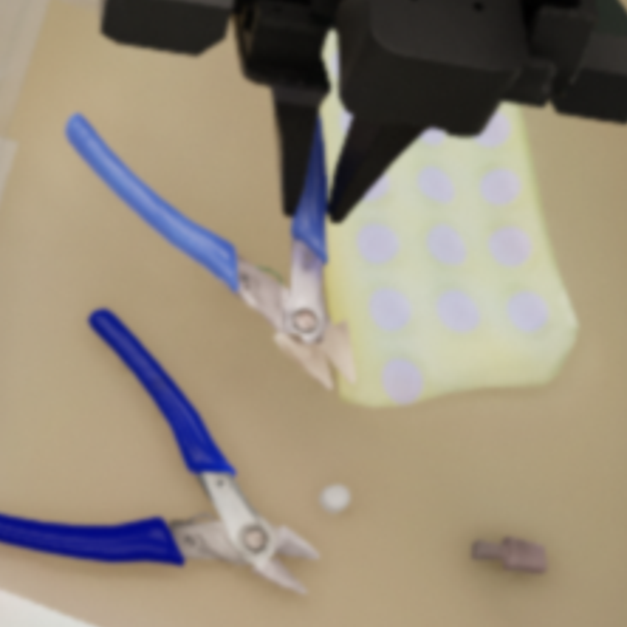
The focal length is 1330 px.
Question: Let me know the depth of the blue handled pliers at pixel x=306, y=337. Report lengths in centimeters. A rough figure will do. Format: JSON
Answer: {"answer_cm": 49}

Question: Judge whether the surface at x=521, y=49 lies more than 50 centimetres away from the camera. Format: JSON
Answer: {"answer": false}

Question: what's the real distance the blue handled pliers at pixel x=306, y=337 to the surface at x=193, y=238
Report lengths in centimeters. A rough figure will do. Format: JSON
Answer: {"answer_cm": 5}

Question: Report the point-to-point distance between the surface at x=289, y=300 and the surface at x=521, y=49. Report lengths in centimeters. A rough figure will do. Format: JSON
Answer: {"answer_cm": 14}

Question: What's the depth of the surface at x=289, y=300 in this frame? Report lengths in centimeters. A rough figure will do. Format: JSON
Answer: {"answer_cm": 49}

